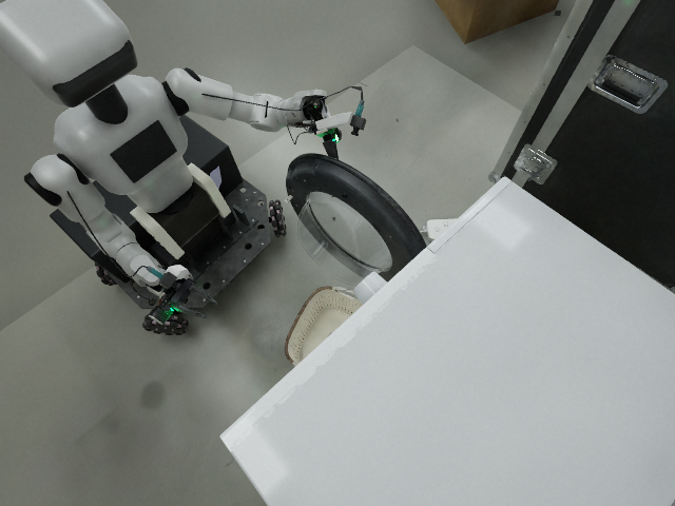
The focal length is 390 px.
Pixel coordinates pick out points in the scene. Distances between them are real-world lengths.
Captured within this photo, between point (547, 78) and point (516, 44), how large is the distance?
1.214m

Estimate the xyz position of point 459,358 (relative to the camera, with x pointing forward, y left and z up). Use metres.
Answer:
(0.532, -0.166, -0.145)

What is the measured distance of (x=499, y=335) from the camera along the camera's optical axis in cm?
54.3

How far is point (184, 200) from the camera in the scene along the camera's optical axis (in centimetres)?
109.7

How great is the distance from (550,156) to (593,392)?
0.969m

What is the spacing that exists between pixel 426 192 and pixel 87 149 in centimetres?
125.8

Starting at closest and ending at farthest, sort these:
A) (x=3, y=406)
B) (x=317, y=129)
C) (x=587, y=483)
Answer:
(x=587, y=483)
(x=317, y=129)
(x=3, y=406)

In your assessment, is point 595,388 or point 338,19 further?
point 338,19

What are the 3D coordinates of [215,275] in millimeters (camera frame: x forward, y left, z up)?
(1371, 428, -80)

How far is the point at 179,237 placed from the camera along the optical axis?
1.140 meters

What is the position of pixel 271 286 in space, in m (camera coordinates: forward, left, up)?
(1.516, 0.256, -0.129)

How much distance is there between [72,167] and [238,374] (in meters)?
0.855

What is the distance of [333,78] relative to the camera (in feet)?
6.636

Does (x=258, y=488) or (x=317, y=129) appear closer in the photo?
(x=258, y=488)

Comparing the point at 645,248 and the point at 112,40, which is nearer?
the point at 112,40

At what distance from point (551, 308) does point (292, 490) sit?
1.392 ft

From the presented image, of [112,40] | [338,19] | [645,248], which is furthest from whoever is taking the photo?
[338,19]

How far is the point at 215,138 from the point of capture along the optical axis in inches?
54.16

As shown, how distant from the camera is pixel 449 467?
47.5 centimetres

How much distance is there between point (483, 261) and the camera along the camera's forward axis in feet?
1.950

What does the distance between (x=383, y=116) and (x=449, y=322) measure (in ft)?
5.038

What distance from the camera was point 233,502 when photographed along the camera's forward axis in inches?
47.23

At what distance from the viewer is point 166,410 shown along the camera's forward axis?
1.328 meters
